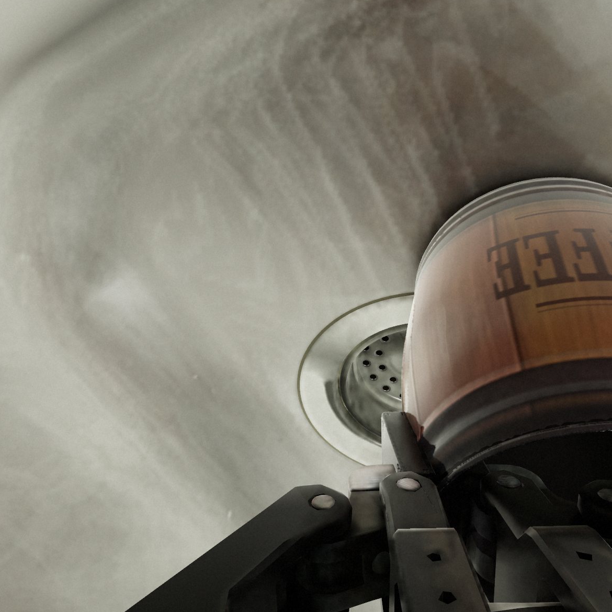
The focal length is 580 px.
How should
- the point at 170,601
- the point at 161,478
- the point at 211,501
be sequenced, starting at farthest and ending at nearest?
the point at 211,501 → the point at 161,478 → the point at 170,601

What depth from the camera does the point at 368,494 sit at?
0.127 metres

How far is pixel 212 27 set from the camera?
0.166 meters

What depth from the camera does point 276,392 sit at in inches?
10.71

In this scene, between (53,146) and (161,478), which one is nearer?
(53,146)

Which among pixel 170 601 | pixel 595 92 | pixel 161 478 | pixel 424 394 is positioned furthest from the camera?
pixel 161 478

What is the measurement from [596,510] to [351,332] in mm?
143

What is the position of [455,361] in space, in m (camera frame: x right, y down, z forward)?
(0.036, 0.013, 0.141)

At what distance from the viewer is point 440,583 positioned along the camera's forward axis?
8.5 cm

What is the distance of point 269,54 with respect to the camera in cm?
17.6

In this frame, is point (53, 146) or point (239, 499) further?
point (239, 499)

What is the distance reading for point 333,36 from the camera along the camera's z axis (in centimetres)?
17.1

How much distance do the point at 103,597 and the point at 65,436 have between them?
0.194 feet

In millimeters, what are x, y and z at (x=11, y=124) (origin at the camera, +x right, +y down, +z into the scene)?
(-88, -54, 172)

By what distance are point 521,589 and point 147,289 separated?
180 mm

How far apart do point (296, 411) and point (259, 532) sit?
17.6cm

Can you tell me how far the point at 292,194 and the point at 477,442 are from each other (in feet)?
0.382

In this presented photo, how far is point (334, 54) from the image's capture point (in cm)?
17.5

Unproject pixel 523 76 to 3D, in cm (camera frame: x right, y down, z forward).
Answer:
(6.5, -6.9, 17.2)

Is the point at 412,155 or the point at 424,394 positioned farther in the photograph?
the point at 412,155

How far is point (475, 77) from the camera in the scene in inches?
6.85

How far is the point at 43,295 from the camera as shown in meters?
0.217

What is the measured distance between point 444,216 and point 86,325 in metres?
0.145
